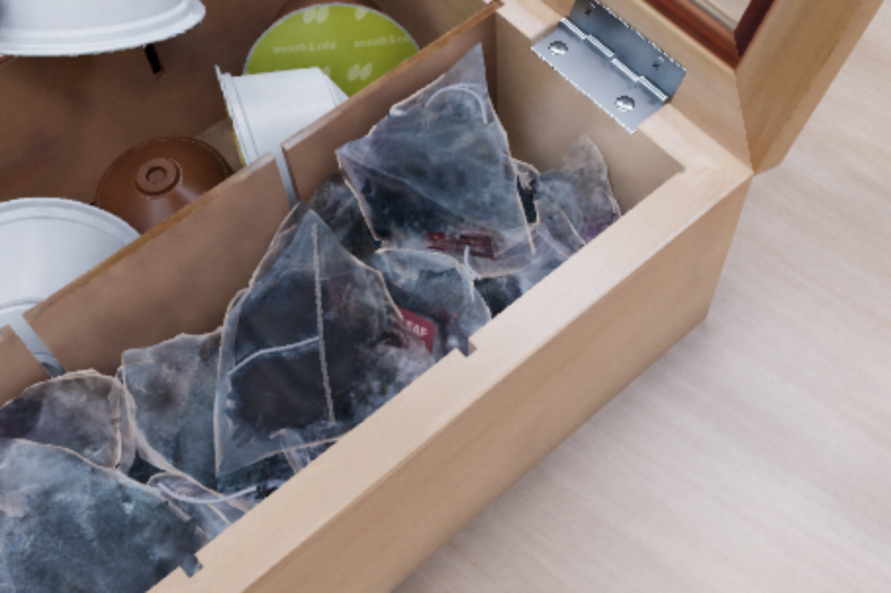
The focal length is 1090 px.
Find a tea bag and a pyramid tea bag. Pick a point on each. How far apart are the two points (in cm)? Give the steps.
Tea bag: pixel (451, 202), depth ≈ 25.9 cm
Pyramid tea bag: pixel (277, 341), depth ≈ 23.8 cm
Gap in the image plane ≈ 4.9 cm
Depth gap = 25.9 - 23.8 = 2.1 cm
Total distance = √(gap in the image plane² + depth gap²) = √(4.9² + 2.1²) = 5.3 cm
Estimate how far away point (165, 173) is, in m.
0.294
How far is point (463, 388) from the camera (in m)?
0.226
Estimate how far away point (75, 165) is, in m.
0.316
